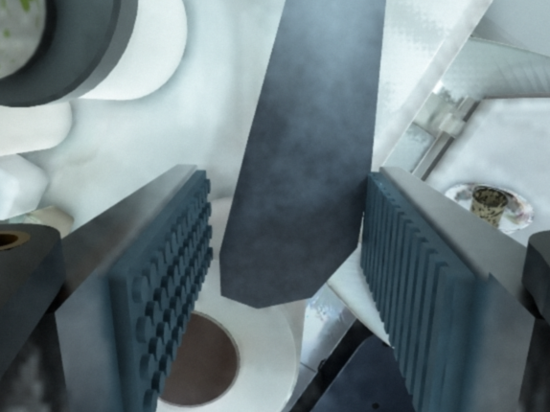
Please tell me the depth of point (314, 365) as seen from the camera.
46.2 inches
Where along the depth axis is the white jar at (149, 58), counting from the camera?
9.9 inches
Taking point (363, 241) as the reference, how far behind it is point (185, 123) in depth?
7.7 inches
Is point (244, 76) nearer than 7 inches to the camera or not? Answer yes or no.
No
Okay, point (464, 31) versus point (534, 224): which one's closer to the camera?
Point (464, 31)
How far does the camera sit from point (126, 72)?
9.4 inches
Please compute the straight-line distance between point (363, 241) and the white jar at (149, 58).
7.1 inches
